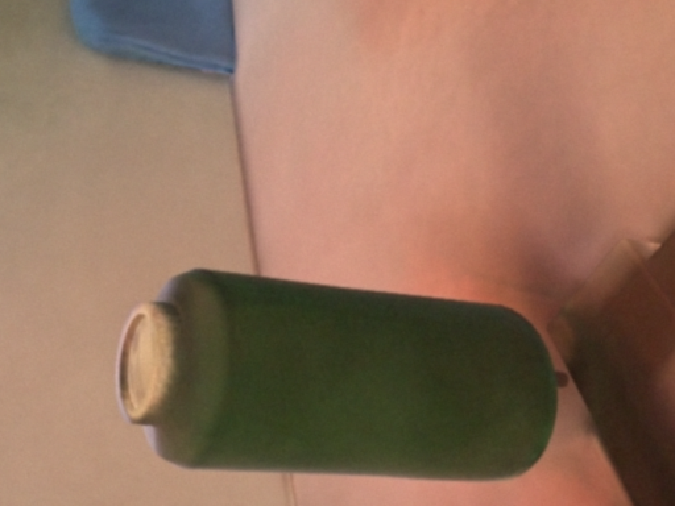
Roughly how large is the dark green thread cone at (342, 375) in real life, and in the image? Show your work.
Actual span ≈ 10.7 cm
Opposite edges: (116, 365), (557, 385)
Span in pixels = √((557 - 116)² + (385 - 365)²) = 441 px
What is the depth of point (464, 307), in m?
0.19
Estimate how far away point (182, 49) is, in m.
0.78
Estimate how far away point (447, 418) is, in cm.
16.6
